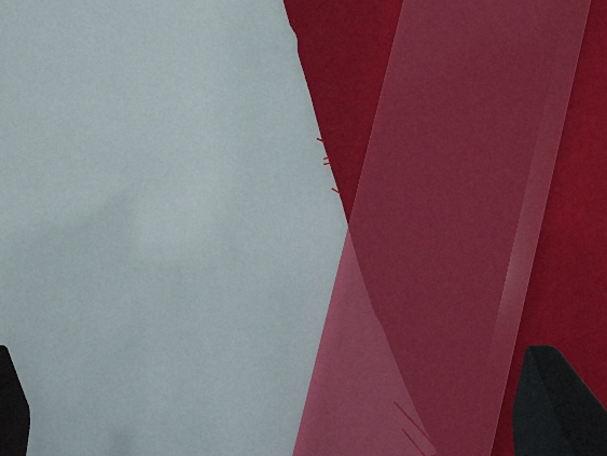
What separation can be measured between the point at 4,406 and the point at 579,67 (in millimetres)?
123

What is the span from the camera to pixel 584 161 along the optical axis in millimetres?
175

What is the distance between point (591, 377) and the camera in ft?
0.557

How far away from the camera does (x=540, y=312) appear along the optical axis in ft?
0.563

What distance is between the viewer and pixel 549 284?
0.172m

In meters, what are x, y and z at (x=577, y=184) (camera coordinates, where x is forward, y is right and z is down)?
(0.174, 0.051, -0.008)

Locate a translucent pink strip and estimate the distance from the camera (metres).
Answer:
(443, 93), 0.174 metres

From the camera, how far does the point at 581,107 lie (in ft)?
0.578

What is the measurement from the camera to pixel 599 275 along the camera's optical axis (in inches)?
6.78

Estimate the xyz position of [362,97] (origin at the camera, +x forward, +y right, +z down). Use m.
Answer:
(0.178, 0.011, -0.025)

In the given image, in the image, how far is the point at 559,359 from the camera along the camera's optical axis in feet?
0.329

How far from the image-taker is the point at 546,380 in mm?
97

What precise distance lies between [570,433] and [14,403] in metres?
0.063
